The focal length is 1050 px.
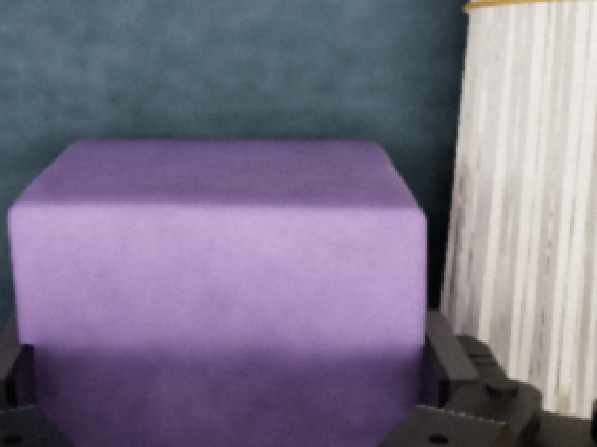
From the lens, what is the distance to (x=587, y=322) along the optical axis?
213 mm

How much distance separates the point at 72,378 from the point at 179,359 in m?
0.019

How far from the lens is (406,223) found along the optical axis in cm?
17.6

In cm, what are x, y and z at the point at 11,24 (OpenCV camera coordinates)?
(-6.7, -4.6, 23.9)

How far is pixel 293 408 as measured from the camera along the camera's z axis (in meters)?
0.184

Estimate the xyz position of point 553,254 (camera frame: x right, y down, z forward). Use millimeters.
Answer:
(50, 6, 210)

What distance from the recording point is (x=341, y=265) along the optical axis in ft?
0.581

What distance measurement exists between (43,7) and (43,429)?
133 millimetres

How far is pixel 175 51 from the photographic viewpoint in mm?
243

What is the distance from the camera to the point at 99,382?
0.181m

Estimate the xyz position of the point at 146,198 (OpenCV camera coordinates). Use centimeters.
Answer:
(-2.6, -0.4, 17.7)

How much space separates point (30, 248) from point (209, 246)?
0.030 meters

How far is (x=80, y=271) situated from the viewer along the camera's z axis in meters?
0.175

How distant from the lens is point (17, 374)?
6.53 inches

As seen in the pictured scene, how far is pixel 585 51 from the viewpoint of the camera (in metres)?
0.201
